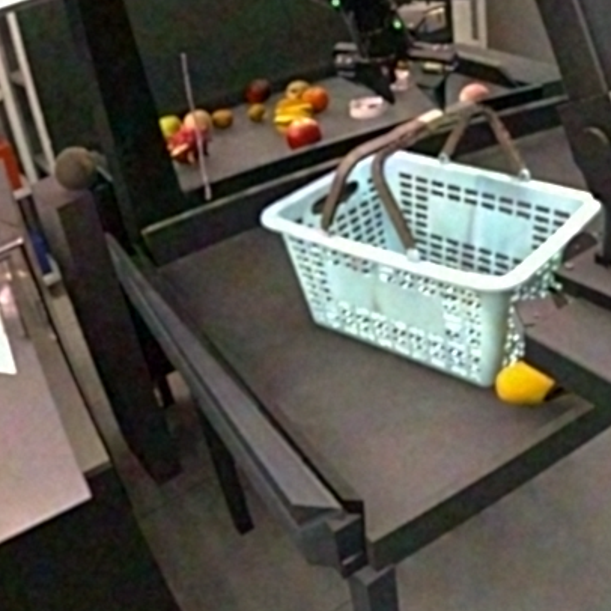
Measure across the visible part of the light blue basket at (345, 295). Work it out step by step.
Actual size ≈ 37.8 cm
Opposite edges: (349, 335), (514, 144)
Size in pixels = √((514 − 349)² + (335 − 144)²) = 252 px
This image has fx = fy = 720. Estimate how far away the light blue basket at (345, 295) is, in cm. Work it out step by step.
Depth = focal length × actual size / size in pixels = 720 × 37.8 / 252 = 108.0 cm
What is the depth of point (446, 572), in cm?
170.5
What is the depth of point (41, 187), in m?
1.583
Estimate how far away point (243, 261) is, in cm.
131.0
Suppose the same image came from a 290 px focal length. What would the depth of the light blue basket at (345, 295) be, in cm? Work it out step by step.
Depth = focal length × actual size / size in pixels = 290 × 37.8 / 252 = 43.5 cm
